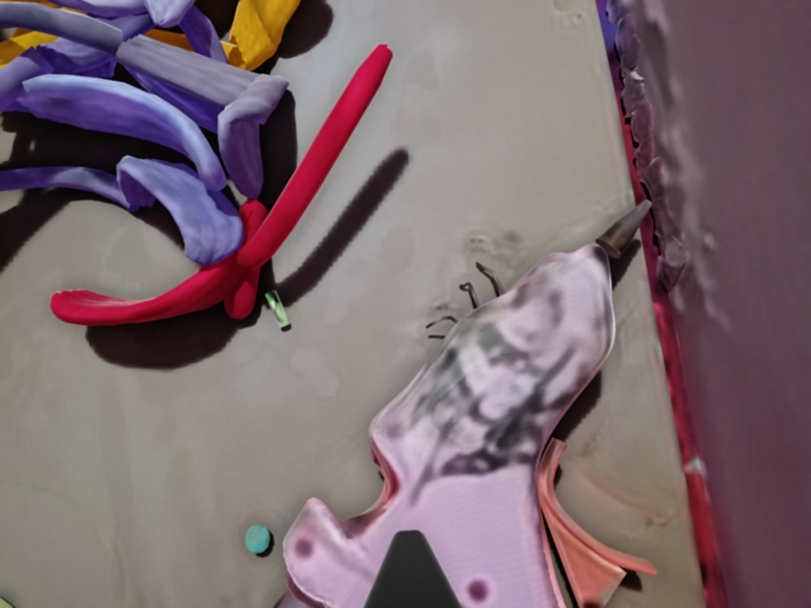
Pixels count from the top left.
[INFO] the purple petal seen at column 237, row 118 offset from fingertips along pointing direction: 7 centimeters
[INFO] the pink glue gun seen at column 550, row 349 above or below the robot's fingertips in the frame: above
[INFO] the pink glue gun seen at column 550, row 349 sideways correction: 3 centimeters to the right
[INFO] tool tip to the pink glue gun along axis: 4 centimeters
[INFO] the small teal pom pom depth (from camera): 15 centimeters
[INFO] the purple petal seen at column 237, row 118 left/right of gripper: left
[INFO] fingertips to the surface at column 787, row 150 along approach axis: 4 centimeters
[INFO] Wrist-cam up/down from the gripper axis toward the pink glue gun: up
